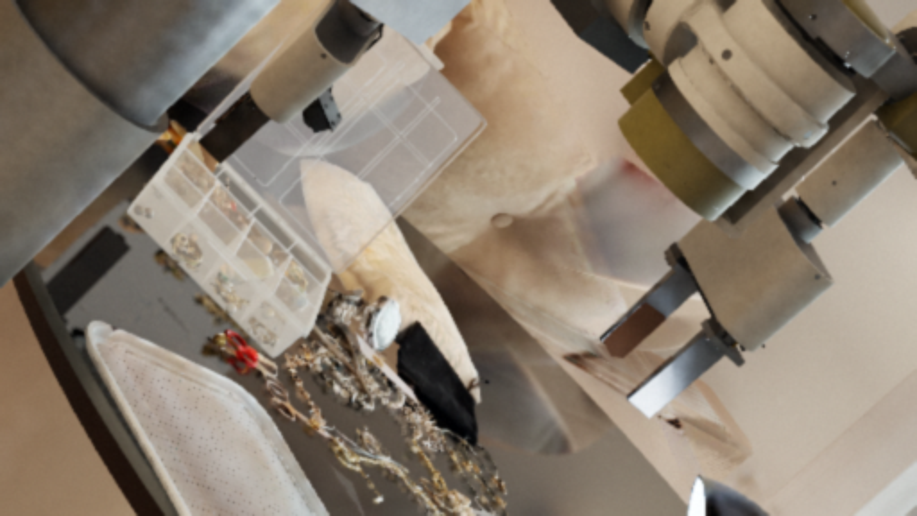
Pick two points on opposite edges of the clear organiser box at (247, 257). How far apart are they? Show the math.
Real span ≈ 18.9 cm
Opposite edges: (159, 169), (314, 324)
Span in pixels = √((314 - 159)² + (324 - 169)²) = 219 px
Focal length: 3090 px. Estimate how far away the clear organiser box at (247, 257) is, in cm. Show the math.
Depth = focal length × real span / span in pixels = 3090 × 18.9 / 219 = 266.7 cm
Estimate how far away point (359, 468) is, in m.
2.50
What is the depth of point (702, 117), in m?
1.80
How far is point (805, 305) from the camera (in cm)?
232.8
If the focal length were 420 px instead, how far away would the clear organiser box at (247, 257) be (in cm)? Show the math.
Depth = focal length × real span / span in pixels = 420 × 18.9 / 219 = 36.2 cm
